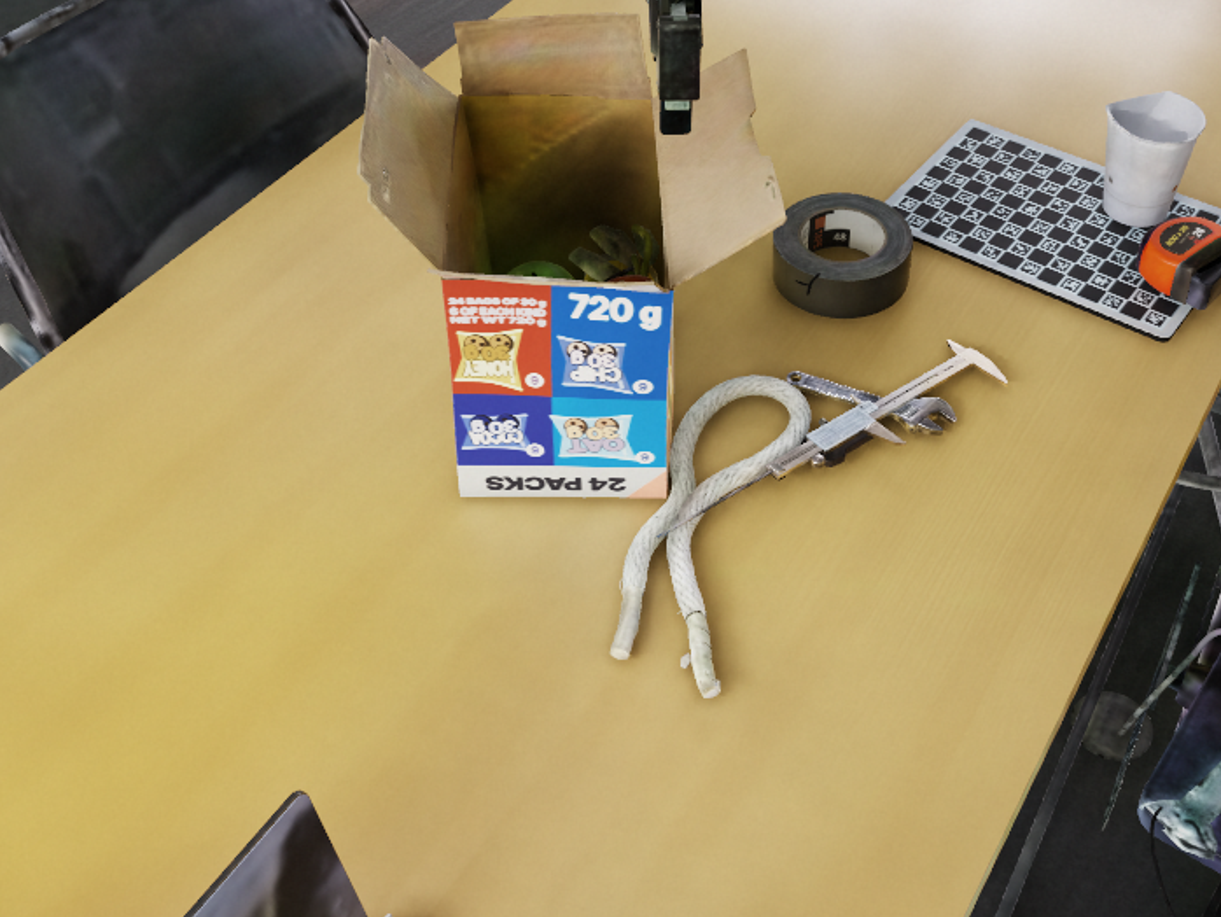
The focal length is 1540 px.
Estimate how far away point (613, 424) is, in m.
1.167
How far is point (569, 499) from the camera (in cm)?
123.3
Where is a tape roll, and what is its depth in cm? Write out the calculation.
Position in the image: (858, 216)
Edge pixels: (771, 255), (911, 255)
Size in the image = 911 − 771 = 140 px
True size ≈ 12.4 cm
Distance = focal length × true size / size in the image = 1540 × 12.4 / 140 = 136.4 cm
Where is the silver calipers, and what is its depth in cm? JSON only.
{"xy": [859, 419], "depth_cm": 126.4}
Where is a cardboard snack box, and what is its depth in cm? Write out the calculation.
Position in the image: (597, 349)
Edge pixels: (571, 14), (571, 496)
Size in the image = 496 − 14 = 482 px
True size ≈ 38.2 cm
Distance = focal length × true size / size in the image = 1540 × 38.2 / 482 = 122.0 cm
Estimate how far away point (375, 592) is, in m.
1.171
